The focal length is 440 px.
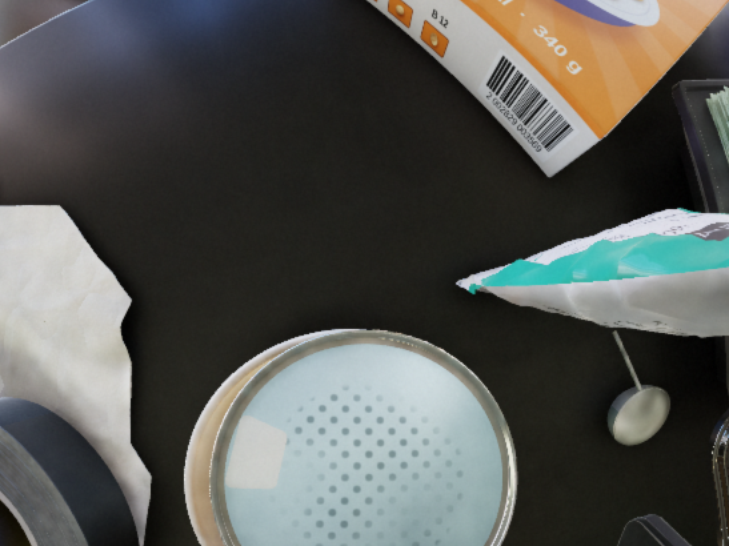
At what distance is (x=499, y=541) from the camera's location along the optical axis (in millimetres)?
101

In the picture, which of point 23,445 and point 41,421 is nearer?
point 23,445

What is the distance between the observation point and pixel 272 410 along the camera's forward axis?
115mm

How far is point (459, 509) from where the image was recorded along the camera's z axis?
0.107m

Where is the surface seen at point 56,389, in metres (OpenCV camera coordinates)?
(-0.168, 0.064, 0.191)

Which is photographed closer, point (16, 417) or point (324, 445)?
point (324, 445)

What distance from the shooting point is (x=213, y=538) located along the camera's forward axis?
0.437ft

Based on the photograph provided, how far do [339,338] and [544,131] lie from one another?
5.85 inches

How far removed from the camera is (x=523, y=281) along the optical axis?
0.410 feet

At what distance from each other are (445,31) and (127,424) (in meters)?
0.261

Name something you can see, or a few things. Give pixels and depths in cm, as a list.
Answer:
- white crumpled sheet (31, 264): 19.9 cm
- tin (352, 441): 11.3 cm

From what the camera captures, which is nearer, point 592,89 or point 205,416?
point 205,416

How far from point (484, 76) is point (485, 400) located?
0.530 feet

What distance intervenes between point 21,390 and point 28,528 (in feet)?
0.282

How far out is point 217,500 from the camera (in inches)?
3.96

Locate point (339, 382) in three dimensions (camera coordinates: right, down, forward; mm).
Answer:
(-7, 31, 121)

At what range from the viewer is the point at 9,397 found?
0.185m

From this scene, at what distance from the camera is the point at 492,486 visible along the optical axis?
0.111 metres
